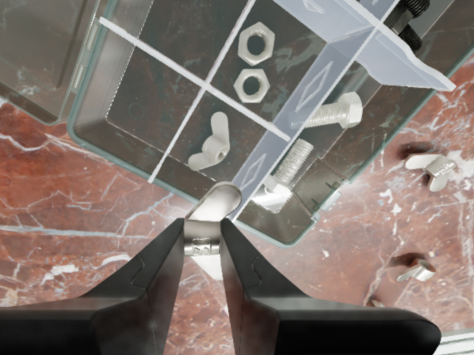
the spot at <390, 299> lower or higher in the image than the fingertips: lower
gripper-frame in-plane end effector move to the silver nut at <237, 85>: right: 1.0 inches; up: 2.5 inches
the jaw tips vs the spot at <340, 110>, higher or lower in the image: lower
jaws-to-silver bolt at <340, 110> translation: right: 4.0 inches; up: 1.9 inches; forward: 3.2 inches
